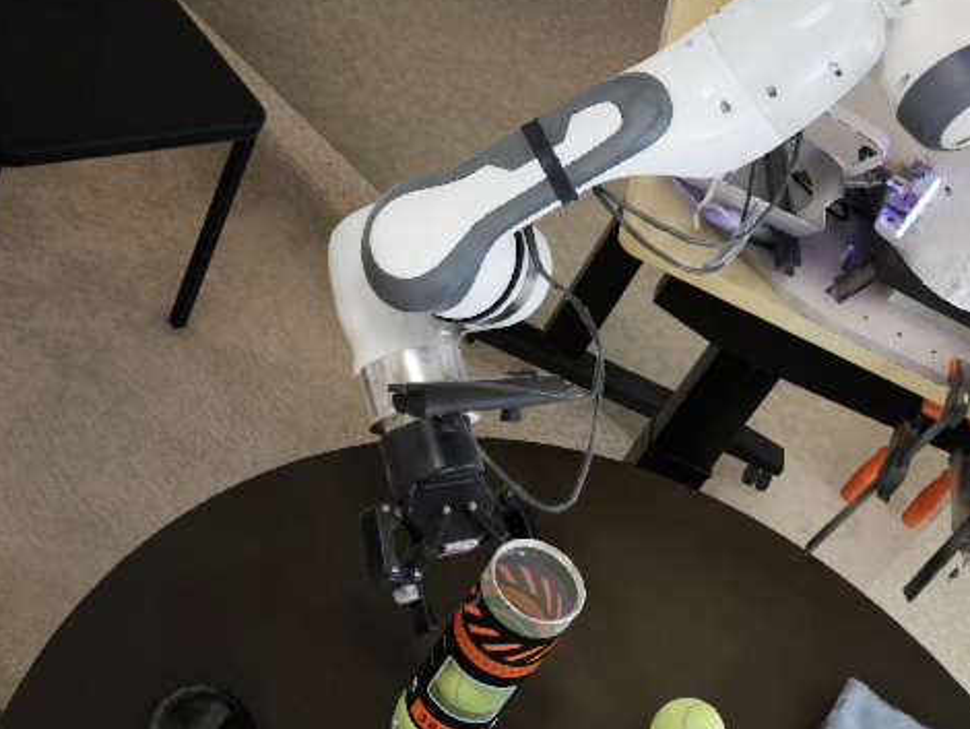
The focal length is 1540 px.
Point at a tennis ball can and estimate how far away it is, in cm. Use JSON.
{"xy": [521, 601], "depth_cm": 119.7}
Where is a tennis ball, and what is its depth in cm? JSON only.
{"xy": [684, 725], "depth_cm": 131.3}
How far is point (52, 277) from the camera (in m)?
2.437
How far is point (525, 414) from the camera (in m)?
2.752
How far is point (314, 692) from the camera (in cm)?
123.0
